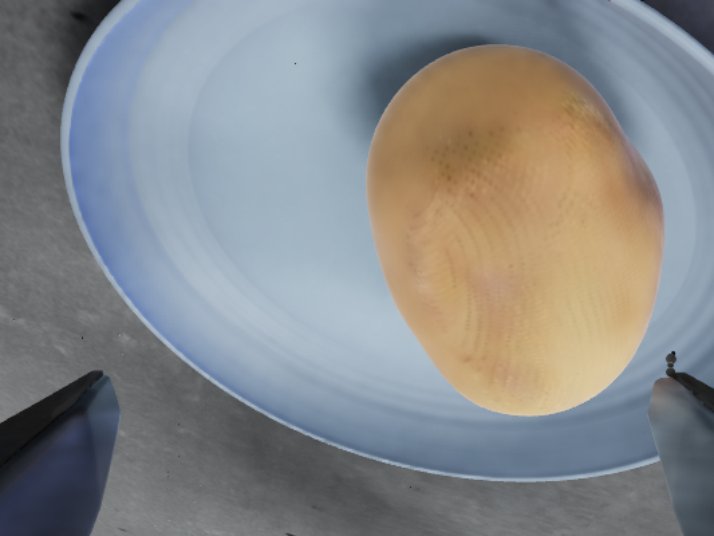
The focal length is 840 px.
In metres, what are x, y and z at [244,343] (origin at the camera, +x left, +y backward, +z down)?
(0.039, -0.292, 0.026)

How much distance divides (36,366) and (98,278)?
90 millimetres

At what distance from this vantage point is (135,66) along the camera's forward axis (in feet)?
0.701

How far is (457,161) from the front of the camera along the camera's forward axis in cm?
15.9

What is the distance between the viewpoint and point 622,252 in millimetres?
166

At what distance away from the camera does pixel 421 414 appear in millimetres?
297

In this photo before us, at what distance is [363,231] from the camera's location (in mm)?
247

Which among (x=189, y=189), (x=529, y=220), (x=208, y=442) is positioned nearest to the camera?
(x=529, y=220)

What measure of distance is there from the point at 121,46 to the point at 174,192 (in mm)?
61

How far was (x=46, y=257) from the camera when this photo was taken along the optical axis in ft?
1.027

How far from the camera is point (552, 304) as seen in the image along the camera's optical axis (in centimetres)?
16.7

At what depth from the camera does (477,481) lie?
1.128 feet

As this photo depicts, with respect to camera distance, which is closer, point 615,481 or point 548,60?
point 548,60

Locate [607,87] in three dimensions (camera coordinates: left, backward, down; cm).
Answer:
(-5.7, -18.9, -4.1)

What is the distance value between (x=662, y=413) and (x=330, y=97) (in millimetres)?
122

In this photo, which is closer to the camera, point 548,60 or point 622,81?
point 548,60

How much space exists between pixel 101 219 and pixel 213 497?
0.734 ft
